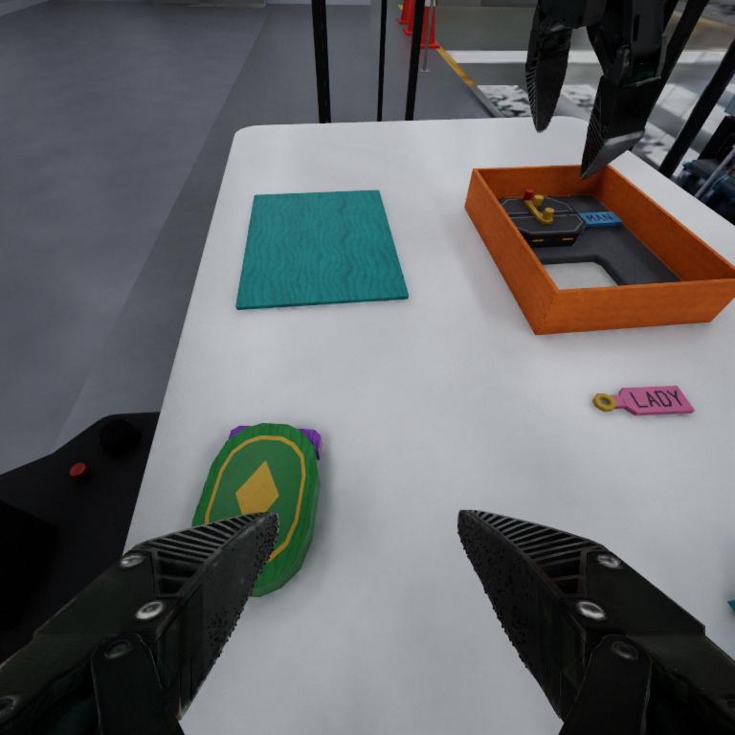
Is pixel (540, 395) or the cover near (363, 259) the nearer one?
Pixel (540, 395)
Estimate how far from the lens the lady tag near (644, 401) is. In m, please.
0.267 m
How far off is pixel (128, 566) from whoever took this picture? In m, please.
0.095 m
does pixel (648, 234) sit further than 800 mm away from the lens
No
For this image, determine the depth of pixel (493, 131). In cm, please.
61.2 cm
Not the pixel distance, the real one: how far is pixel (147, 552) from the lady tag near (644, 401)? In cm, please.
30.7 cm
